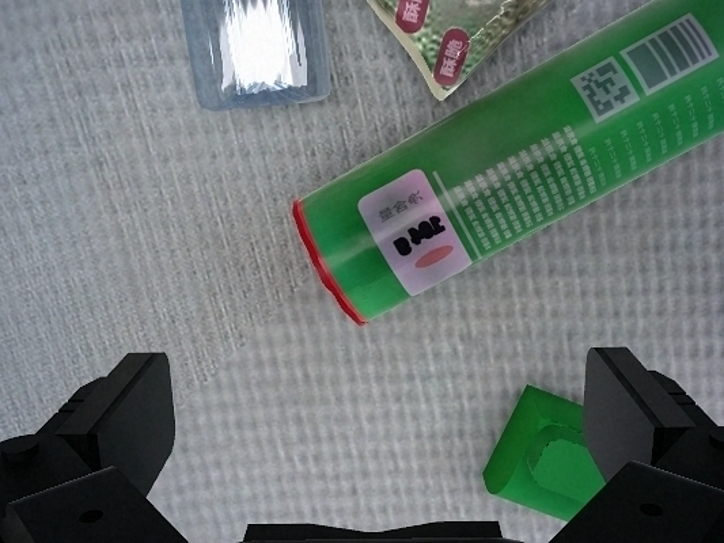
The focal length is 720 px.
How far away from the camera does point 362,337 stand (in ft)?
1.248

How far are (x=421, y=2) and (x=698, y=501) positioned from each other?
254 mm

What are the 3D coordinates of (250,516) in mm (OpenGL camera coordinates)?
(-63, -138, -409)

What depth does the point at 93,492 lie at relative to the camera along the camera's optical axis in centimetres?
8.5

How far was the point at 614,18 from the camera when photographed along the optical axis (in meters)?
0.337

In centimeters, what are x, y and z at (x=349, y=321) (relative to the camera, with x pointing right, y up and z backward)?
(-0.6, -2.6, -37.8)

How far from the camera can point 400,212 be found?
0.978ft

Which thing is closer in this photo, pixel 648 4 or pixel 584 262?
pixel 648 4

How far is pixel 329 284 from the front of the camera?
30.5 centimetres

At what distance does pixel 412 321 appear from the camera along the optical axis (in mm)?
377

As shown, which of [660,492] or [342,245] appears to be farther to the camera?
[342,245]

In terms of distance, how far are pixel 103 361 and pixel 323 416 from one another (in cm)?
12.1

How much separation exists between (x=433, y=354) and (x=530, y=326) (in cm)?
5.3

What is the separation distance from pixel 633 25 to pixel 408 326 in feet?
0.586

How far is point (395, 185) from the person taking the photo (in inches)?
11.89

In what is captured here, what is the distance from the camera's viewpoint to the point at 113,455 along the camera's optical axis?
0.388 feet

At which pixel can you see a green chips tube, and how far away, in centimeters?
(592, 125), 28.6 centimeters

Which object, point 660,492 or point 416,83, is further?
point 416,83
